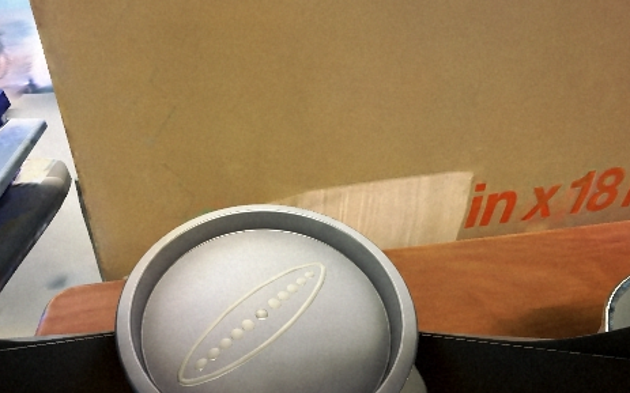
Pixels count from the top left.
**Question:** Is pixel (529, 121) more in the foreground than pixel (200, 155)?
**Answer:** no

**Question:** Checking: how far is pixel (512, 55) from my camera right now, in metres? Digits only.
**Answer:** 0.215

**Question:** What's the camera-distance offset of pixel (163, 140) beyond pixel (234, 327), in metres? Digits only.
**Answer:** 0.086

**Question:** Would you say pixel (301, 370) sits under 0.16 m away from the camera?
**Answer:** yes

**Question:** Depth to pixel (426, 86), please. In metres, please. Digits only.
**Answer:** 0.205

